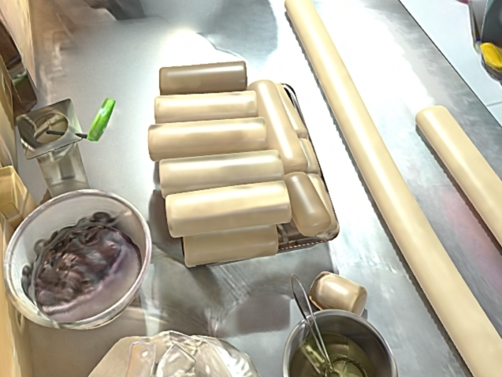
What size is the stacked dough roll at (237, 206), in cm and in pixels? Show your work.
Real size ≈ 15.9 cm
Opposite edges: (166, 216), (289, 200)
Size in the image = √((289 − 166)² + (216 − 200)²) = 124 px
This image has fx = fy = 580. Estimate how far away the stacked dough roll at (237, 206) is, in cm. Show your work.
Depth = focal length × real size ÷ size in the image = 580 × 15.9 ÷ 124 = 74.4 cm
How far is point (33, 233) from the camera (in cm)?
79.4
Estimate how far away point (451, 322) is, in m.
0.731
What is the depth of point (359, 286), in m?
0.759
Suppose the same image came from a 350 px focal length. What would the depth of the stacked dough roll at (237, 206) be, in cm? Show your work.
Depth = focal length × real size ÷ size in the image = 350 × 15.9 ÷ 124 = 44.9 cm
